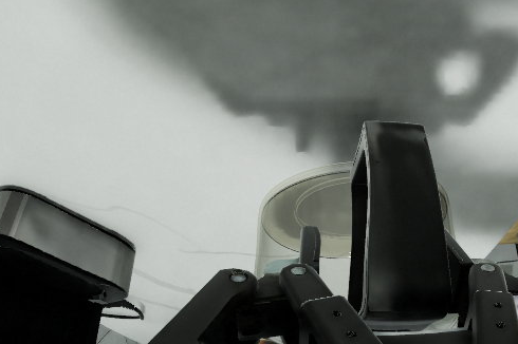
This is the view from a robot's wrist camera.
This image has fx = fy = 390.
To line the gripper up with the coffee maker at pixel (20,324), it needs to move 12 inches to the left.
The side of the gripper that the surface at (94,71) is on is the left.
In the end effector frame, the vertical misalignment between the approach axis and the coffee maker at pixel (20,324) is 6 inches down.
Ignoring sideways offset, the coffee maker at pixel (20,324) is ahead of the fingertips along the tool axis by 3 inches.
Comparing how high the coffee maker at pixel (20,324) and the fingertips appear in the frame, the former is lower.
